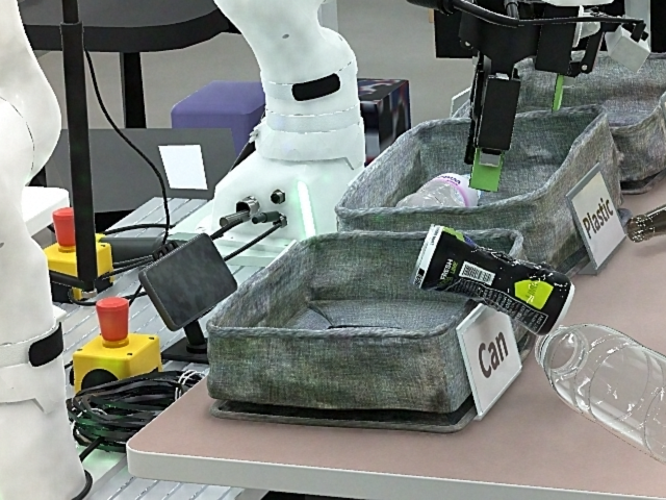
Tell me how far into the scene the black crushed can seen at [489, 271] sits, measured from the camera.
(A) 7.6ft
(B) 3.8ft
A

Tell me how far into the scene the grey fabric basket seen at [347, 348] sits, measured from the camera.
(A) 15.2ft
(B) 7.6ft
B

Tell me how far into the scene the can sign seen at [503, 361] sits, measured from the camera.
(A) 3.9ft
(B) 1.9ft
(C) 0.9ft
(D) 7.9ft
D

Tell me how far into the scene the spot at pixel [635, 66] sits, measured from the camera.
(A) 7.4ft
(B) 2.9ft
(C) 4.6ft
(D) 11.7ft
A

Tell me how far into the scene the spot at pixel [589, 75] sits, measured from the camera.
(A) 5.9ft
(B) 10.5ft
B

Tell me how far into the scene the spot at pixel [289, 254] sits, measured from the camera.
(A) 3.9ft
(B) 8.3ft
B

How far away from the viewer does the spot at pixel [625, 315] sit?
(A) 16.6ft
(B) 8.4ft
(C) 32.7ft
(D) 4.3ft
B

